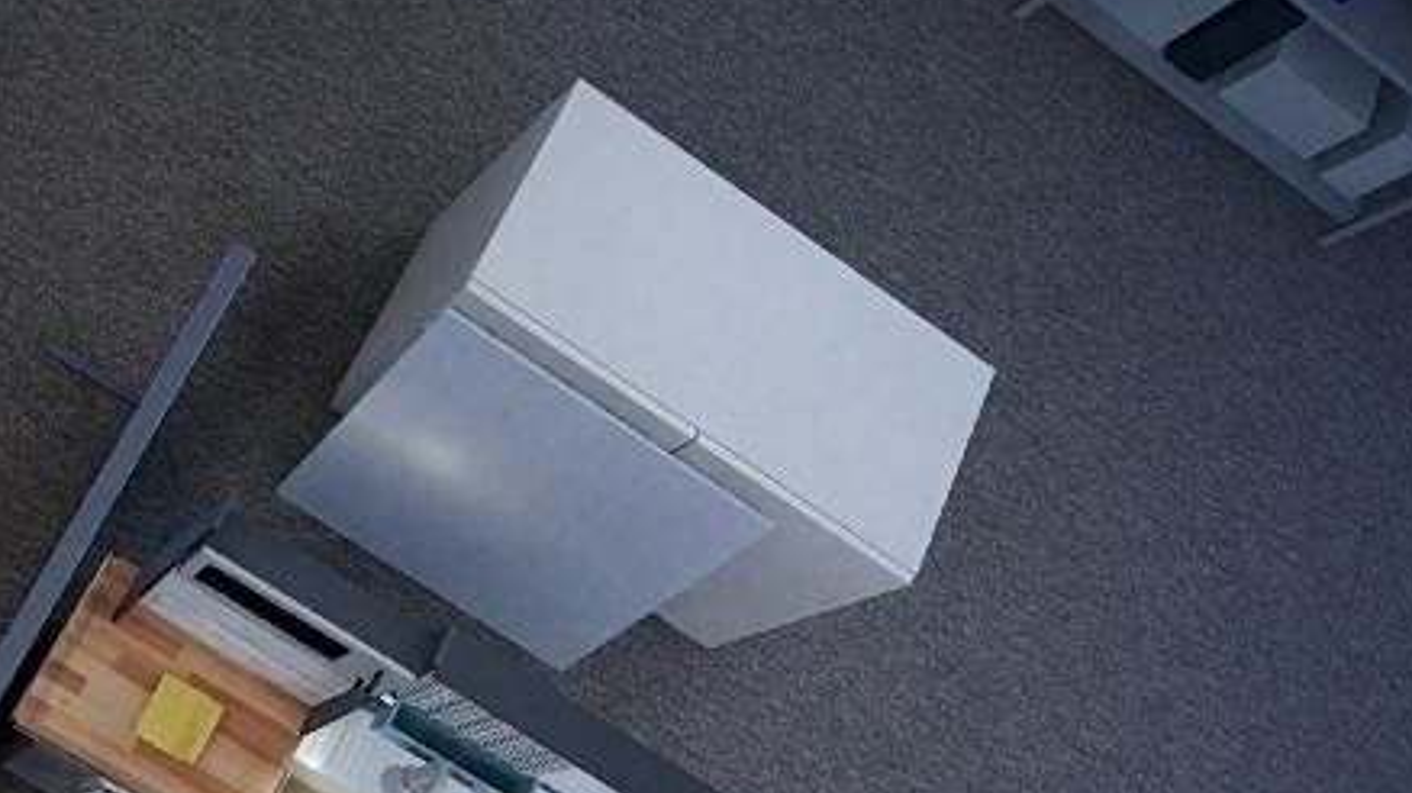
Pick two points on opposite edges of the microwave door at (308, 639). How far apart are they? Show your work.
True span ~ 31.5 cm
Endpoints: (185, 564), (389, 689)
Apparent span = sqrt((389 - 185)**2 + (689 - 564)**2) = 239 px
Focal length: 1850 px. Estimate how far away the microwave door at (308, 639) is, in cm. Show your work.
Depth = focal length * true span / apparent span = 1850 * 31.5 / 239 = 243.8 cm
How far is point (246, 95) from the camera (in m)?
3.635
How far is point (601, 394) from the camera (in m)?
2.973
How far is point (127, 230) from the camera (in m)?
3.464
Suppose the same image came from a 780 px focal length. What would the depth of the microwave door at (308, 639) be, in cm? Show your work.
Depth = focal length * true span / apparent span = 780 * 31.5 / 239 = 102.8 cm
